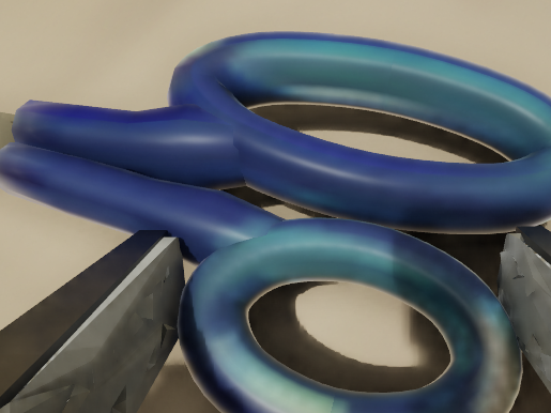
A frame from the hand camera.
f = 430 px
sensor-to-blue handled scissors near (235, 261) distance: 7 cm
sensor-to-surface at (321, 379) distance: 8 cm
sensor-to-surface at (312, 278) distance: 7 cm
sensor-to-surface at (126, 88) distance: 12 cm
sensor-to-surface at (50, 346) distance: 4 cm
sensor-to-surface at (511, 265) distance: 6 cm
